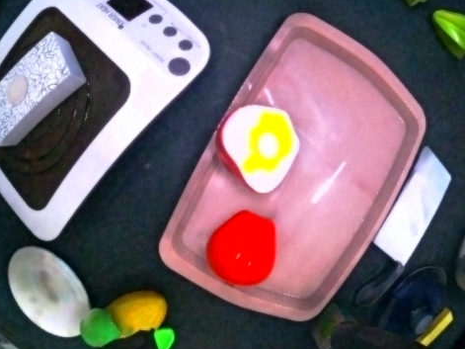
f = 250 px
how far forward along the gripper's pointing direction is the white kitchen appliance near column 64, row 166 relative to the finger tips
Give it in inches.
Around 2.1 in
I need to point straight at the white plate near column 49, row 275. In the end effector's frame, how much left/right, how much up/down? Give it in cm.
17.2 cm left, 1.1 cm down
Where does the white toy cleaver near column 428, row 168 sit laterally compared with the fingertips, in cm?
17.9 cm right
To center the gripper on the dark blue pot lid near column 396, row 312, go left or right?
Right
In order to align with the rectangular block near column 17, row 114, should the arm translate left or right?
Left
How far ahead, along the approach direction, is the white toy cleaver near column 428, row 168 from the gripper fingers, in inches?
Around 3.9 in
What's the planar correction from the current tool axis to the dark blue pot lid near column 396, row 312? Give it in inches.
6.5 in right, 2.3 in down
